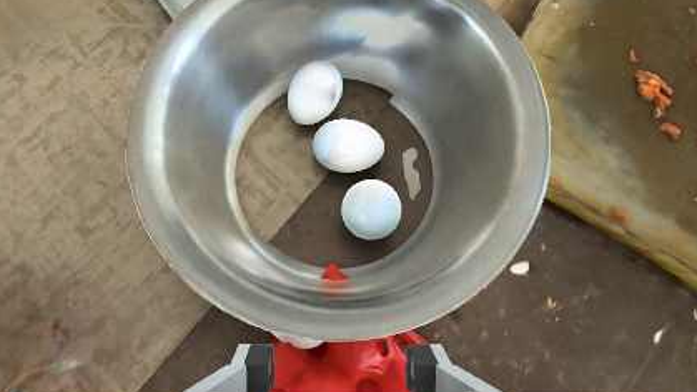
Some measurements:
To fit around the white egg near (x=315, y=87), the fingers should spread 6 centimeters.
The large metal pot appears at a camera distance of 24 centimeters.
